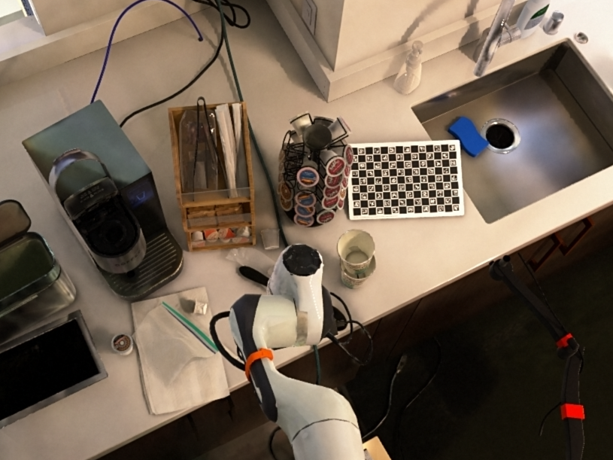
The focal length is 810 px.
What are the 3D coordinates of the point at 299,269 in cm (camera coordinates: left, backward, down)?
(1.2, -142.1, 6.9)

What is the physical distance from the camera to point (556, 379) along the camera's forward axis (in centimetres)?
284.0

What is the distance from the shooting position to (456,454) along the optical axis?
272.1 centimetres

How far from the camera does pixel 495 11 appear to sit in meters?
2.260

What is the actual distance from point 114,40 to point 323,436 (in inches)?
57.37

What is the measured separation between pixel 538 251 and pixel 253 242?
859 mm

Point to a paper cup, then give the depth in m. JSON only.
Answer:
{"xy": [353, 239], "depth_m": 1.918}

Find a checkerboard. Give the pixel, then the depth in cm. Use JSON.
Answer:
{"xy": [419, 169], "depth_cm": 211.9}

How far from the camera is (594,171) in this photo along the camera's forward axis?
238.6 cm

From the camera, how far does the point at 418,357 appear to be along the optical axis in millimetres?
2845

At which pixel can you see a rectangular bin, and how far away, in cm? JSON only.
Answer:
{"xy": [4, 300], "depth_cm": 174.9}

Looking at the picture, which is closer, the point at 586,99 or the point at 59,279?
the point at 59,279

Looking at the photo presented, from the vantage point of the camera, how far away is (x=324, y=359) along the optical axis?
7.250 feet

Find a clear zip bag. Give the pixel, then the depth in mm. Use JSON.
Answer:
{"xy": [174, 354], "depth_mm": 1895}

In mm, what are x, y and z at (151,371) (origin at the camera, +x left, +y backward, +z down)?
(367, -1915, 335)

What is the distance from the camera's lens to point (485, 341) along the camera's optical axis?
288.0 centimetres

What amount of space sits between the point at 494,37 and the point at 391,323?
0.799m

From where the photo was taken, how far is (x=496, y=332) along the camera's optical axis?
2.895 m

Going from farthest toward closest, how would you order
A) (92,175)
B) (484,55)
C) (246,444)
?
(246,444) > (484,55) > (92,175)

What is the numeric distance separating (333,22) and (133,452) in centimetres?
119.8

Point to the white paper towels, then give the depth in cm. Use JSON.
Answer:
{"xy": [200, 383], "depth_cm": 191.3}

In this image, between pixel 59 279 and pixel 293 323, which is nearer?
pixel 293 323

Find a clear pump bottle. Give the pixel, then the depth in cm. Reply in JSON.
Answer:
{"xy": [406, 74], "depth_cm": 218.5}
